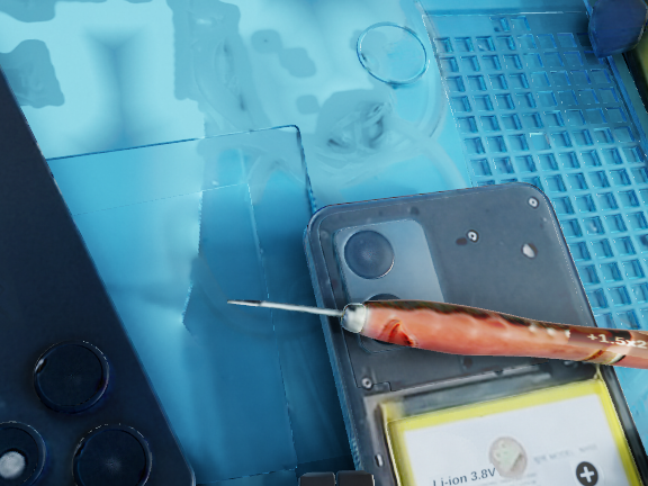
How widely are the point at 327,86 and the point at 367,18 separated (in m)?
0.035

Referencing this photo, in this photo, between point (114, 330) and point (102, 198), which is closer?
point (114, 330)

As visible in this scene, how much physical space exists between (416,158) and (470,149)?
0.071ft

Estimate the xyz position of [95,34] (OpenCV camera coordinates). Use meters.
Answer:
(-0.076, -0.069, 0.242)

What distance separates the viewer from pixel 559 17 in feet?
0.952

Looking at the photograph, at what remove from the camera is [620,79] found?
0.922 feet

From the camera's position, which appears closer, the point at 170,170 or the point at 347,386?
the point at 347,386

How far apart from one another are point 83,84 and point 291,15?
7.8 centimetres

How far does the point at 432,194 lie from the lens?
0.212m

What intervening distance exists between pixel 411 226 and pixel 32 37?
0.138m

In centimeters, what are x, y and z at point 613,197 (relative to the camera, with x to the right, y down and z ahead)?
(10.1, -1.6, 26.2)

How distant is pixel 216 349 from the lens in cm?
21.1

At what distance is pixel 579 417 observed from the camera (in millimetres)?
195

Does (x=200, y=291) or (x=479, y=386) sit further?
(x=200, y=291)

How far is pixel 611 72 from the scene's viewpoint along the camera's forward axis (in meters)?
0.284

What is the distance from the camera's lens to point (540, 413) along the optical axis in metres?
0.193

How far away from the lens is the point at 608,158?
0.884ft
